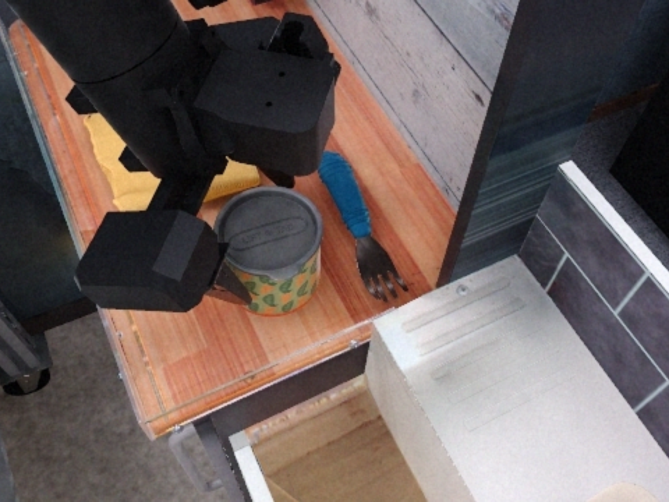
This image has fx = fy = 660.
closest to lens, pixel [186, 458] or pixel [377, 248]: pixel [377, 248]
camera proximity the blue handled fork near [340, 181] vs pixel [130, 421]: the blue handled fork near [340, 181]
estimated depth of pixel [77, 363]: 97.5 cm
